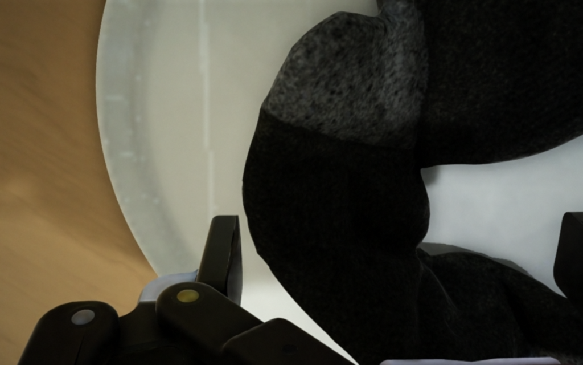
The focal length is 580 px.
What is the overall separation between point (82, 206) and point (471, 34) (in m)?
0.20

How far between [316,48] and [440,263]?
0.11 m

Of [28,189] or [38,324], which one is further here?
[28,189]

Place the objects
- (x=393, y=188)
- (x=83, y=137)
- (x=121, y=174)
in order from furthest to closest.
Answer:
(x=83, y=137) → (x=121, y=174) → (x=393, y=188)

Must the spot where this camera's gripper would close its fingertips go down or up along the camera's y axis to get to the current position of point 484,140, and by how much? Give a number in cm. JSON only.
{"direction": "up", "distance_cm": 2.5}

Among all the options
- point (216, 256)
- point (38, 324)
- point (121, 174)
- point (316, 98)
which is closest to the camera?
point (38, 324)

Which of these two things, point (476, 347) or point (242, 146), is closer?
point (476, 347)

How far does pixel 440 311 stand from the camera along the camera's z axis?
195 mm

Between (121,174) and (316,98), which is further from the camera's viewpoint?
(121,174)

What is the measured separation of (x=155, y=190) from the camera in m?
0.25

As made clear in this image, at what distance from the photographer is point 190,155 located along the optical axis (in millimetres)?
236

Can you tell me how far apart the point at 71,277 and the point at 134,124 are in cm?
12.3

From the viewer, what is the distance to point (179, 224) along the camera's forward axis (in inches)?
10.11

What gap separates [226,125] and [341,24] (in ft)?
0.29

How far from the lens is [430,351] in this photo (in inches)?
7.23

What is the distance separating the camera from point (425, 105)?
18.4cm

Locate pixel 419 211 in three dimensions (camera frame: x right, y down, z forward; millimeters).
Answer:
(44, 10, 198)

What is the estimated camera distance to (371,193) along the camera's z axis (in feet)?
0.61

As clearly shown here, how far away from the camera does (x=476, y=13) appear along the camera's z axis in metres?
0.17

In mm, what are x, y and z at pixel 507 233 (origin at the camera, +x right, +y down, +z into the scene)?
(79, 19, 213)

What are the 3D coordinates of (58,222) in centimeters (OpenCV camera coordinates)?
(-11.9, 2.0, 29.6)

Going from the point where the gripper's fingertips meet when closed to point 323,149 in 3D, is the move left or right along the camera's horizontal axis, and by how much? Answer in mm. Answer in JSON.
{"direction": "left", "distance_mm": 20}

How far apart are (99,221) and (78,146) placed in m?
0.04

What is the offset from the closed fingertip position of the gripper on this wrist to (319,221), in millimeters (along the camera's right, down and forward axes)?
(-21, 0, 4)

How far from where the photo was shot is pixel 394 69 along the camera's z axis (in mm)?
169

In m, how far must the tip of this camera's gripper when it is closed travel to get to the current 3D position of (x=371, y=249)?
0.02

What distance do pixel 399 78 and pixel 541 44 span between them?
4.3 centimetres
